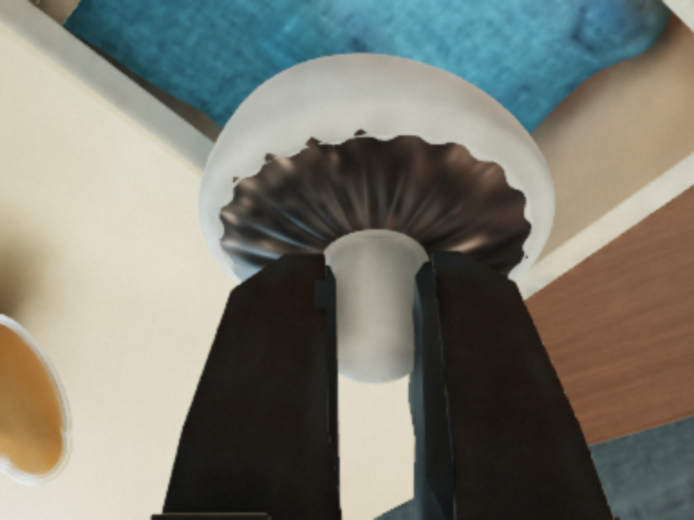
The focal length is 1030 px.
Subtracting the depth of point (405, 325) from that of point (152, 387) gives 10.2 centimeters.
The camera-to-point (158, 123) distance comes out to 17.8 centimeters.
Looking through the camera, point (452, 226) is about 12.6 centimeters away.
